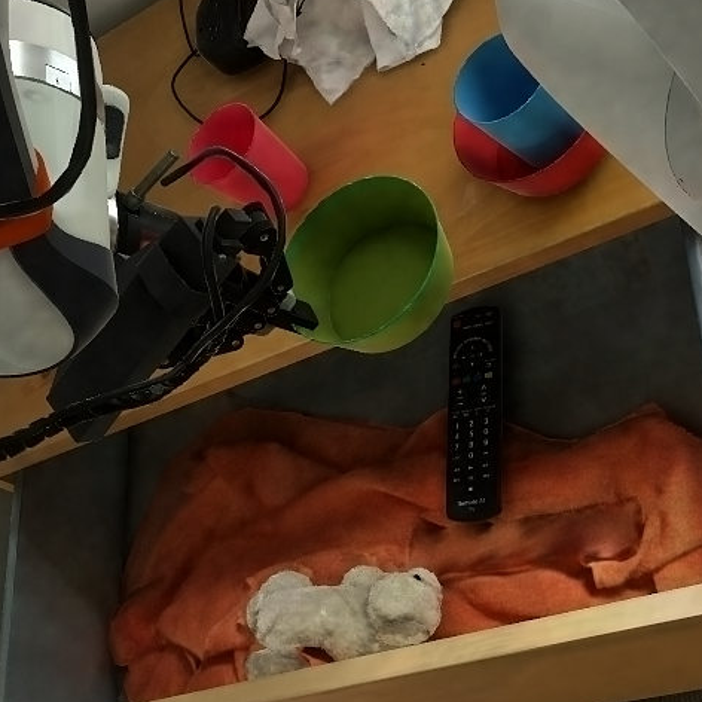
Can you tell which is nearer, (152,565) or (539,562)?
(539,562)

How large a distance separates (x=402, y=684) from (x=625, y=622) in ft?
0.636

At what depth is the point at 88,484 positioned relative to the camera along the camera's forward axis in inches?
54.05

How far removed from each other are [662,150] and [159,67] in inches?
37.46

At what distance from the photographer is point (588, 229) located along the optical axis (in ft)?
2.941

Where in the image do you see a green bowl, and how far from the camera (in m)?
[366,246], 0.871 m

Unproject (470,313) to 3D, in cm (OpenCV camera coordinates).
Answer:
(11.3, -3.6, 119.5)

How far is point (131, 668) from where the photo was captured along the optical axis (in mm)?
1303

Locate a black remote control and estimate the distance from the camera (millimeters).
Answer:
(469, 381), 1157 millimeters

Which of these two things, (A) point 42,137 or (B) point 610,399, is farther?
(B) point 610,399

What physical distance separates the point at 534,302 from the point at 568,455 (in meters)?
0.169

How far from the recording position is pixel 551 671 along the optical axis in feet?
2.992

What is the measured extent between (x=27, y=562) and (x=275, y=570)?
273 millimetres

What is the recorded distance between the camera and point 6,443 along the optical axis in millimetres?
550

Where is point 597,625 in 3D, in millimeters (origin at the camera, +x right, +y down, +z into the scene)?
(163, 182, 830)

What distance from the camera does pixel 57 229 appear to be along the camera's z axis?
51.4 cm

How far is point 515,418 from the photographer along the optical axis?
3.765ft

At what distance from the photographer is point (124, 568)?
1.369 meters

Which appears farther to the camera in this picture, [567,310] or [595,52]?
[567,310]
